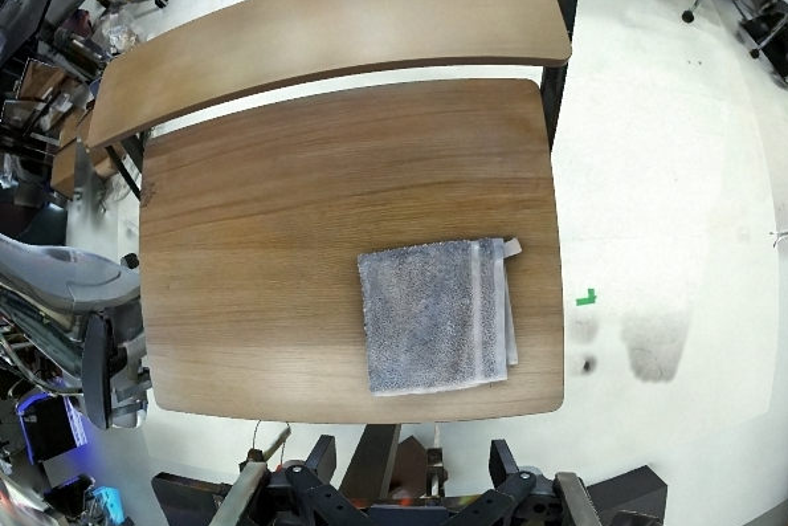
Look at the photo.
Q1. From the wrist camera view, how far is pixel x=539, y=118 from the fingertips? Tell me briefly.
A1. 41.6 cm in a straight line.

Q2. From the wrist camera view, how far is the gray towel seen at x=458, y=297 from the fingertips? Tell me briefly.
A2. 22.5 cm in a straight line.

Q3. From the wrist camera view, how far is pixel x=212, y=72 from the fingertips? Tell me briefly.
A3. 42.2 cm in a straight line.

